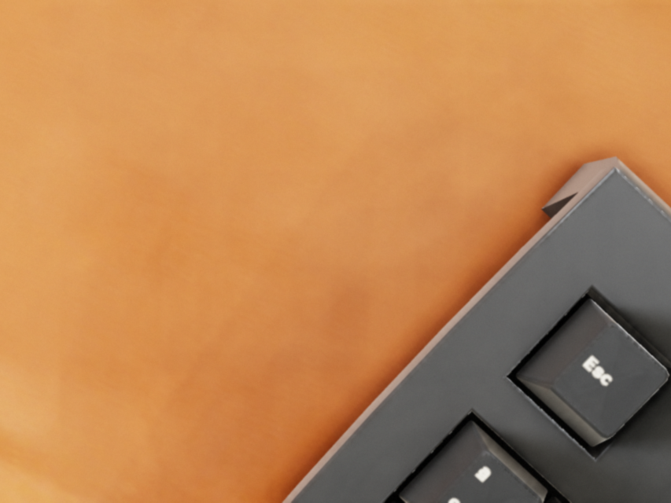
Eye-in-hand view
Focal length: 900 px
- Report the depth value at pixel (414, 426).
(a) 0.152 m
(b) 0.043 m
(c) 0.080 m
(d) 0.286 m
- a
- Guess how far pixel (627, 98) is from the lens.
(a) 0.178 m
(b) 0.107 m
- a
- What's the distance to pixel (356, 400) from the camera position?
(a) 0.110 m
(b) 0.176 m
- b
